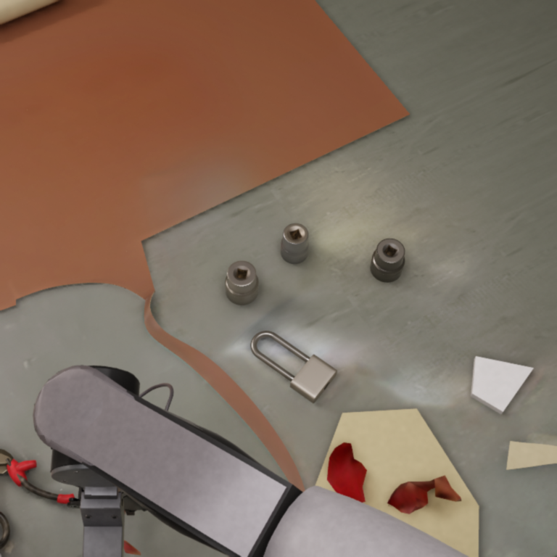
<question>What's the depth to the grey metal cylinder at <236, 275>? Answer in centimeters. Answer in JSON.</question>
<answer>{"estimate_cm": 113.5}</answer>
<question>How far back from the lens is the flat cream cutout at <517, 460>? Answer in centimeters. Answer in JSON.</question>
<answer>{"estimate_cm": 107.1}</answer>
<question>I'm trying to figure out if point <132, 137> or the leather offcut at <352, 473> is closer to the camera. Which? Answer in JSON.</question>
<answer>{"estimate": "leather offcut at <352, 473>"}</answer>
<question>how far away is the padlock at <312, 386> from the camera in this shot
Answer in centimeters. Answer in JSON.</question>
<answer>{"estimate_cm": 109.1}</answer>
<question>Give the depth of point <52, 539> relative to the camera. Answer in centimeters. Answer in JSON.</question>
<answer>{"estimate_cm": 101.6}</answer>
